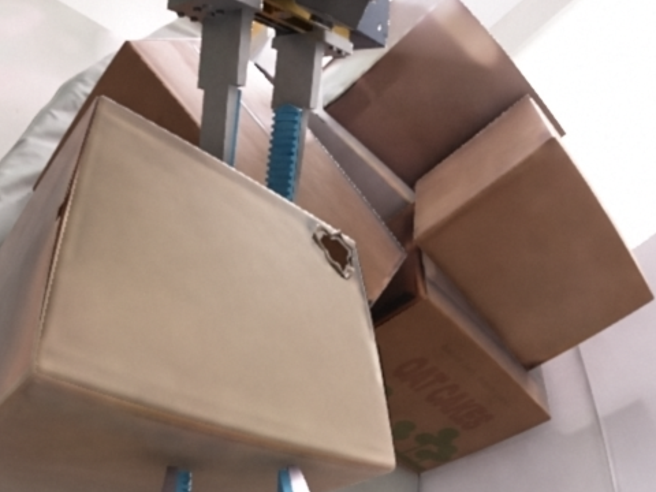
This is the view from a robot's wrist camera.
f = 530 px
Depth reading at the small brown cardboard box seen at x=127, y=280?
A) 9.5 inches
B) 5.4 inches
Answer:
B
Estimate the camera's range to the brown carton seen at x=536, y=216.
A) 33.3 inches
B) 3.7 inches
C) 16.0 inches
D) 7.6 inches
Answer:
C
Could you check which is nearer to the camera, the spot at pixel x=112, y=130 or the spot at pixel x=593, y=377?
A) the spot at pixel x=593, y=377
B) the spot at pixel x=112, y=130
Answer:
B
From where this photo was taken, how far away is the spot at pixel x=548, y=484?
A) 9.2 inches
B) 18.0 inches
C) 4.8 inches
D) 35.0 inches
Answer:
B
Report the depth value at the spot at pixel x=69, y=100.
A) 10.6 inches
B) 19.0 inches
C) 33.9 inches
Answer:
B
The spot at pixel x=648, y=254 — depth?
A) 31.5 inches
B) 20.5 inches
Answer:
B
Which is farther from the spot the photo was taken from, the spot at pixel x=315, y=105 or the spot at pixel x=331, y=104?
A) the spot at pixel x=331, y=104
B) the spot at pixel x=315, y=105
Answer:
A
